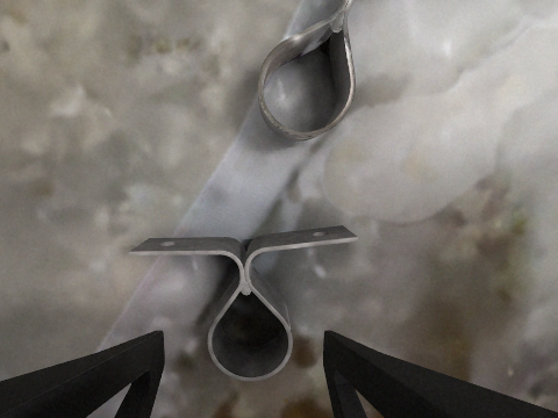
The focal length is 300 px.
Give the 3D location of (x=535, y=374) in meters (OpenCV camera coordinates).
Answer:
(0.133, 0.087, 0.166)

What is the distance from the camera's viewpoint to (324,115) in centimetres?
13.9

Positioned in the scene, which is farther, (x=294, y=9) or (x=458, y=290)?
(x=458, y=290)

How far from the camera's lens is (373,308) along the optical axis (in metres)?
0.155

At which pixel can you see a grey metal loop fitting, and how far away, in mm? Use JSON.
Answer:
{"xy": [297, 44], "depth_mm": 117}

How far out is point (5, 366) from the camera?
148mm

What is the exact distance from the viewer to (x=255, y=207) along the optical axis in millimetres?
144

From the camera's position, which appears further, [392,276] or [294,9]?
[392,276]

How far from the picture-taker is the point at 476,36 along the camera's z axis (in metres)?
0.138

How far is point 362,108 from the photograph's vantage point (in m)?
0.140

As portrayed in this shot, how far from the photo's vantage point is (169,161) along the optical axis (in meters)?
0.138

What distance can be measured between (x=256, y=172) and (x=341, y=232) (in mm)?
48

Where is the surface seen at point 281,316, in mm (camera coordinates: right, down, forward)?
(1, 47, 128)

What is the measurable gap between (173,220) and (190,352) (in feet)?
0.235

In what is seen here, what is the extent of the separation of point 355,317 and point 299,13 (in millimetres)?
148

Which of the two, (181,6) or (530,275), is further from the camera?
(530,275)

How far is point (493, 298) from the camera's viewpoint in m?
0.158

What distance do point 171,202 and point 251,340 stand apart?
8.3cm
